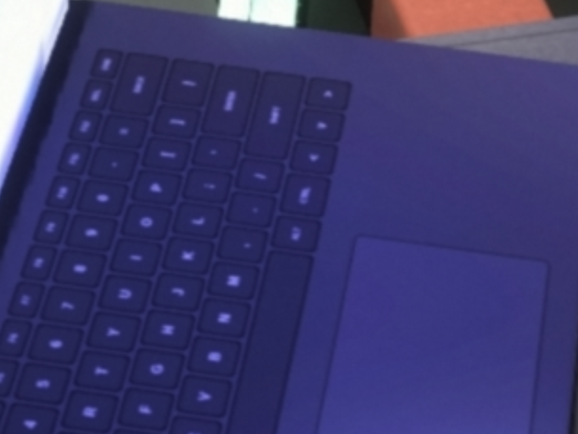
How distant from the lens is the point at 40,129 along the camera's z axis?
0.926 meters

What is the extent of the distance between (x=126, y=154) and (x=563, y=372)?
0.201 m

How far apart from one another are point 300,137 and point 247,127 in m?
0.022

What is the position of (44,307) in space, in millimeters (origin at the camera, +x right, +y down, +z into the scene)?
(-92, 34, 858)

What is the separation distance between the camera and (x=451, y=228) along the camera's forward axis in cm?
89.4

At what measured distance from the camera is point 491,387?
0.837 m

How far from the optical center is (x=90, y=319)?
0.854 metres

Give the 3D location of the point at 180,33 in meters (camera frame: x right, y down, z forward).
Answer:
(-0.046, -0.078, 0.971)

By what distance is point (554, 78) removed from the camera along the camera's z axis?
37.73 inches

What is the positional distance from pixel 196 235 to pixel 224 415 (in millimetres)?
91

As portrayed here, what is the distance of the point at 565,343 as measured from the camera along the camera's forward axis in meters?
0.853

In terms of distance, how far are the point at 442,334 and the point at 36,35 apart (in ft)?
0.695

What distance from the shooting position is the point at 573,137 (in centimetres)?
93.3

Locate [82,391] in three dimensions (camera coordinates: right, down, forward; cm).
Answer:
(-7.5, 6.3, 83.0)

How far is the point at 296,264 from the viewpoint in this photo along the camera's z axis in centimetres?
87.7

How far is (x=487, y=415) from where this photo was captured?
0.827 m
